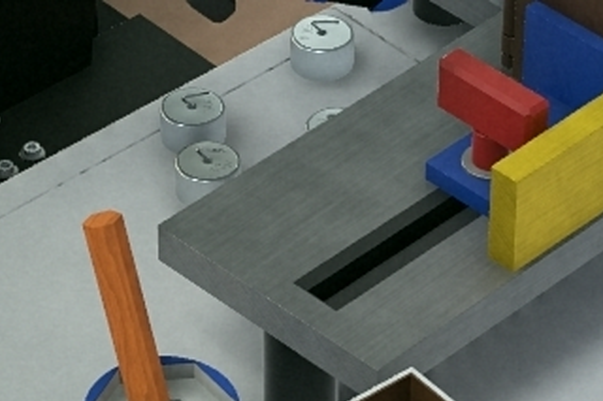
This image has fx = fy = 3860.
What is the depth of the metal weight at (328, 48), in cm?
144.8
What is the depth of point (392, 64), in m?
1.499
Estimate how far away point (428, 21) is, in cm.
151.4
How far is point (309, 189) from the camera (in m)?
1.346
